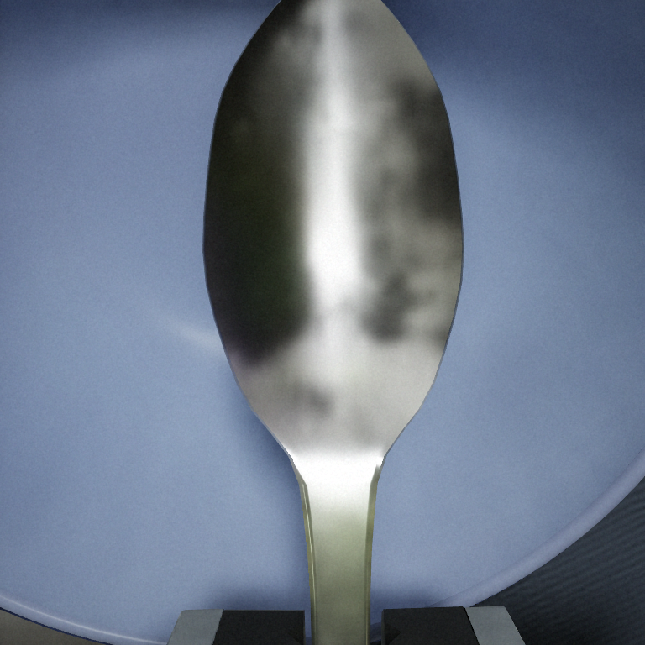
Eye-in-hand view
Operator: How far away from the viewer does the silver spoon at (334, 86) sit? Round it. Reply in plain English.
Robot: Approximately 3 inches.
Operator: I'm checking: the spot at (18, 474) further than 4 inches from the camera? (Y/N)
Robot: Y
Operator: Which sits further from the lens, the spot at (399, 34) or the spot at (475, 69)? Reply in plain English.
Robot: It would be the spot at (475, 69).
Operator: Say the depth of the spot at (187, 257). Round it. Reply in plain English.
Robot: The camera is 6 inches from the spot at (187, 257).
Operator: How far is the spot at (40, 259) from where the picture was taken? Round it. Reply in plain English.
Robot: It's about 6 inches away.
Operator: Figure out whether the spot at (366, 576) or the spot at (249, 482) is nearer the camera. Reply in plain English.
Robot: Going with the spot at (366, 576).
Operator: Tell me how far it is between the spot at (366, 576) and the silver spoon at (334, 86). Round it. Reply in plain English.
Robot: ~2 inches
